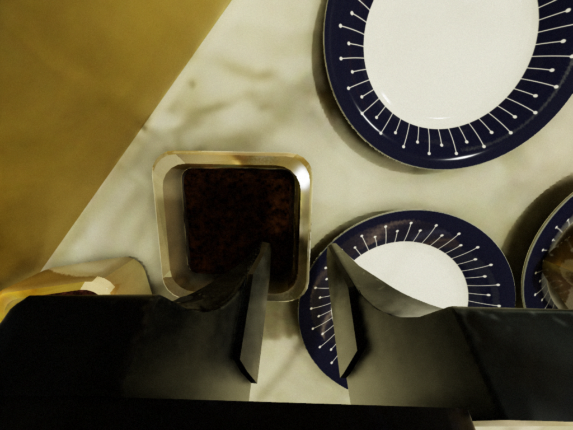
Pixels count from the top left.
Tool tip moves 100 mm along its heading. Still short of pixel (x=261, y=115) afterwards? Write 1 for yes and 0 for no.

0

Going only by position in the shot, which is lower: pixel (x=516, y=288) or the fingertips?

Pixel (x=516, y=288)

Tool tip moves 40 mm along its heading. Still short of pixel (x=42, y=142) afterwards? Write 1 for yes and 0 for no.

0

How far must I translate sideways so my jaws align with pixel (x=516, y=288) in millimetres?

Right 169 mm

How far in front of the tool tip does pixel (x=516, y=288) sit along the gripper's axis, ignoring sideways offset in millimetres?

~6 mm

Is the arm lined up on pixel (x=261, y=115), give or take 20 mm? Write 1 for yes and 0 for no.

0

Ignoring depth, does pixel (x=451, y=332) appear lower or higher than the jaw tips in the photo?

Lower

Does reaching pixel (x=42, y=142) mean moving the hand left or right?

Left

